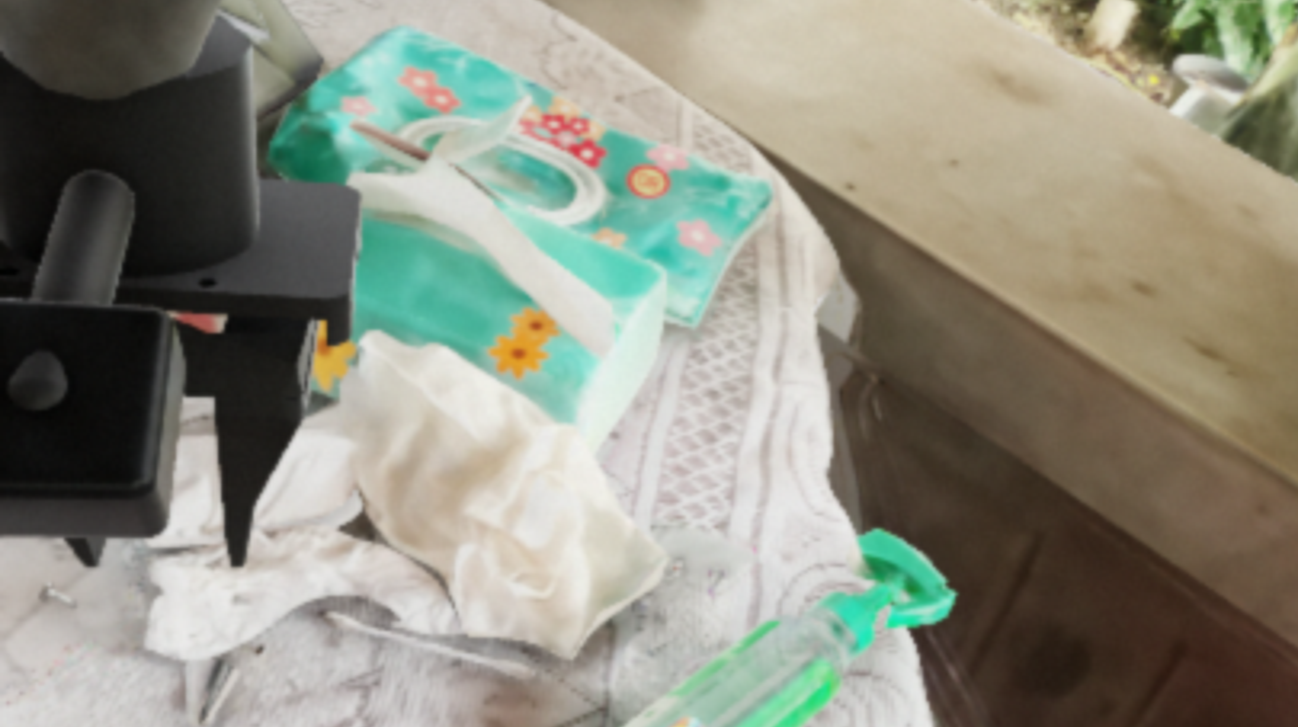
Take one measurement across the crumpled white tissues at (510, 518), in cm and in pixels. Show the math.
Real size ≈ 13.4 cm
Endpoints: (359, 340), (600, 624)
Size in pixels = √((600 - 359)² + (624 - 340)²) = 372 px
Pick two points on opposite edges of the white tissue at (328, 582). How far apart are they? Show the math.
Real size ≈ 9.0 cm
Endpoints: (154, 600), (429, 573)
Size in pixels = √((429 - 154)² + (600 - 573)²) = 276 px
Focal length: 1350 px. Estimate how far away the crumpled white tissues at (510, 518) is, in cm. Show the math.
Depth = focal length · real size / size in pixels = 1350 · 13.4 / 372 = 48.6 cm
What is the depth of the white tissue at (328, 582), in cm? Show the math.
Depth = focal length · real size / size in pixels = 1350 · 9.0 / 276 = 44.0 cm
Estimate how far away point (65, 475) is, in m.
0.241
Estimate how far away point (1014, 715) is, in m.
1.016
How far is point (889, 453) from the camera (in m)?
0.968
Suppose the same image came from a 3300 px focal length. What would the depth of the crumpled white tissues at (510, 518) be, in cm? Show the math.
Depth = focal length · real size / size in pixels = 3300 · 13.4 / 372 = 118.9 cm
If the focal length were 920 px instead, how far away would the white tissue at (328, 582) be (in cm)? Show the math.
Depth = focal length · real size / size in pixels = 920 · 9.0 / 276 = 30.0 cm
